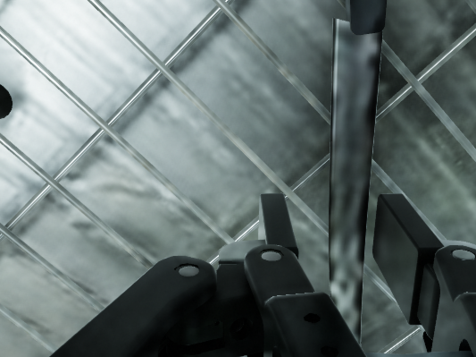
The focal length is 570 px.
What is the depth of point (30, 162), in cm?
18.8
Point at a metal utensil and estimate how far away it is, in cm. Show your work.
Pixel: (352, 130)
Endpoints: (329, 169), (371, 172)
Size in the image = sqrt((371 - 329)^2 + (172 - 169)^2) = 42 px
Actual size: about 1.3 cm
Depth = focal length * actual size / size in the image = 570 * 1.3 / 42 = 17.6 cm
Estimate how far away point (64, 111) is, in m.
0.202
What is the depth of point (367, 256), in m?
0.227
